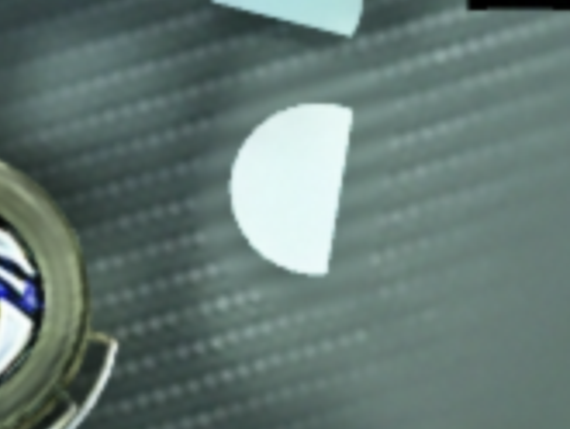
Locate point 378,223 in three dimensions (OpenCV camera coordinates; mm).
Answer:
(13, 1, 190)

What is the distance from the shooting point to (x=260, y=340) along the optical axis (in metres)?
0.192

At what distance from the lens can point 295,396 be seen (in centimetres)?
19.1

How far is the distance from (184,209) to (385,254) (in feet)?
0.091

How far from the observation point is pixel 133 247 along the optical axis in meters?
0.195

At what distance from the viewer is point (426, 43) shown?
19.1 cm

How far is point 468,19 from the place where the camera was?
0.623 feet

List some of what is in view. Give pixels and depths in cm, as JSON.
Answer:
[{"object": "half circle scrap", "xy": [298, 150], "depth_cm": 19.0}]

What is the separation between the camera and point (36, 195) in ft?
0.632

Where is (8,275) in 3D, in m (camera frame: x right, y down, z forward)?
(-0.036, 0.008, 0.193)

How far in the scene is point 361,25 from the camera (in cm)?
19.2

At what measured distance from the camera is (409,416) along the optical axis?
0.188 m
